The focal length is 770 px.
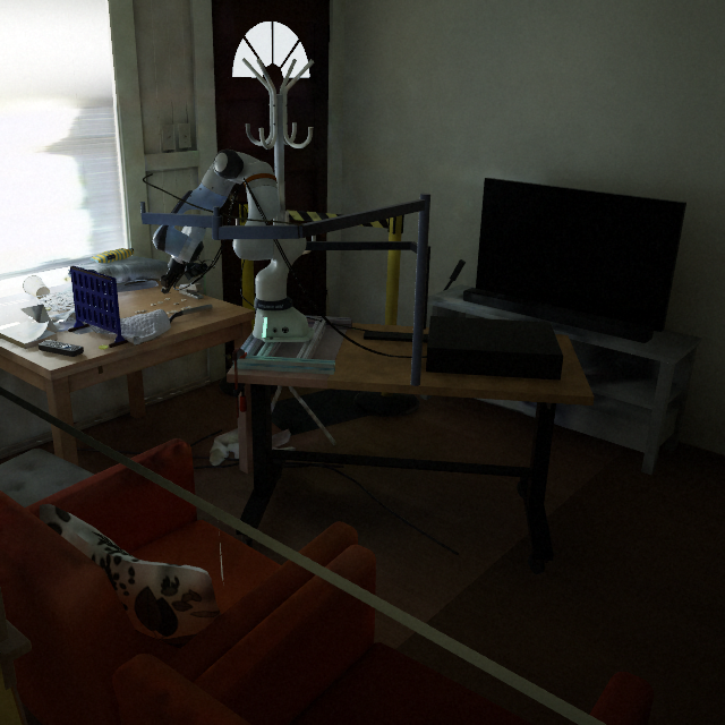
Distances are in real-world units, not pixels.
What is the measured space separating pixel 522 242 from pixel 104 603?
282.7cm

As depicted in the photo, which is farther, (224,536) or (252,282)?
(252,282)

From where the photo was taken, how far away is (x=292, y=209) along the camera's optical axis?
454.3 cm

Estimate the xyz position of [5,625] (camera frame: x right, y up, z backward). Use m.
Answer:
(-0.655, -0.483, -1.418)

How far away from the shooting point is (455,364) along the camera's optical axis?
2603 millimetres

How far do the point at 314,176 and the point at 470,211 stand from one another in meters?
0.996

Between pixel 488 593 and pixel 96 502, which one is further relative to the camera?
pixel 488 593

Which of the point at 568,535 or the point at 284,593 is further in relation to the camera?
the point at 568,535

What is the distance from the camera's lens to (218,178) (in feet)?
9.280

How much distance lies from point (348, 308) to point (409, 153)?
1.102 meters

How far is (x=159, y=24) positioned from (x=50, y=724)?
117.34 inches

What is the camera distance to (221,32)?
383.3cm

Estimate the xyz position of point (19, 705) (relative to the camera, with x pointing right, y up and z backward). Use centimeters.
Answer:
(-74.5, -74.5, -168.2)

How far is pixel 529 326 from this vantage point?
9.271ft

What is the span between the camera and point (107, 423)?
3.841 m

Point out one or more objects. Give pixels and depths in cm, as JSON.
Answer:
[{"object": "coat stand", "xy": [276, 109], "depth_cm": 312.5}, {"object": "flat black box", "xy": [488, 352], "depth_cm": 257.6}, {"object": "white towel", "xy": [147, 325], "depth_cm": 287.9}, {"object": "blue gameboard", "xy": [88, 291], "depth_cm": 278.4}]

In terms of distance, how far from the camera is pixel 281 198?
10.727 ft

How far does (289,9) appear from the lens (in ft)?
13.542
